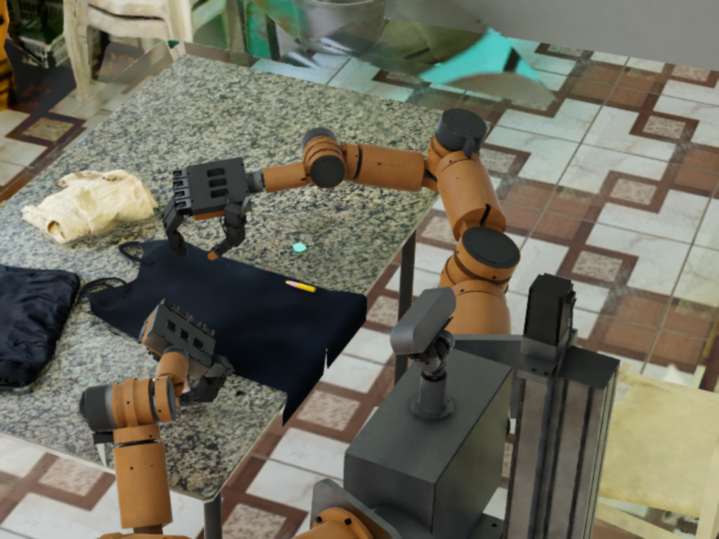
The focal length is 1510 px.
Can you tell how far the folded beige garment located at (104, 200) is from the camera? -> 3.35m
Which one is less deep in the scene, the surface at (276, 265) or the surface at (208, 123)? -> the surface at (276, 265)
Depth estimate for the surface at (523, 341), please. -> 2.30m
